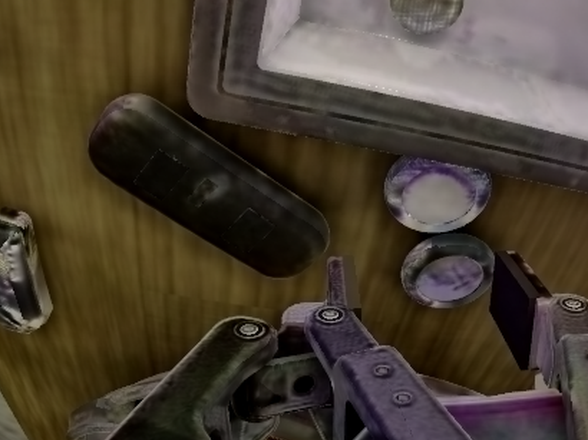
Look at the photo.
- From end to end, how long is the small black remote at pixel (161, 178)? A rough figure will do. Spell it out.
- Nine centimetres
- please estimate depth for the small black remote at pixel (161, 178)
A rough figure will do. Spell it out.
- Eighteen centimetres
- Need depth of the small shiny oblong block at pixel (9, 264) from the camera. A rough figure will do. Spell it out.
- Twenty centimetres
- What's the straight distance from the small round disc at pixel (435, 284) over to the small shiny oblong block at pixel (9, 264)? A rough figure will do. Spell it out.
- Seventeen centimetres
